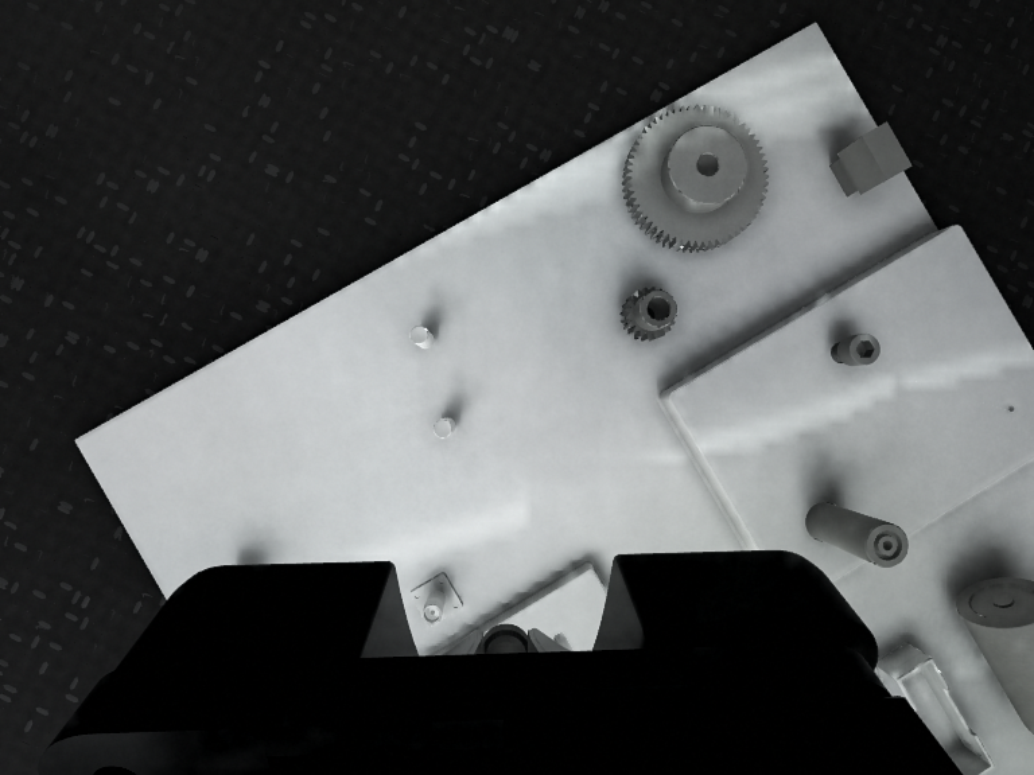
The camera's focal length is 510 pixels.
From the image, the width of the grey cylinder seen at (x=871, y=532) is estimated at 15 millimeters.
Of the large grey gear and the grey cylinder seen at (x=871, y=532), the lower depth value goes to the grey cylinder.
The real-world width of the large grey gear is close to 63 millimeters.
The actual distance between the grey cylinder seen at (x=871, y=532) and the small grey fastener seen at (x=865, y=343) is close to 76 millimeters.
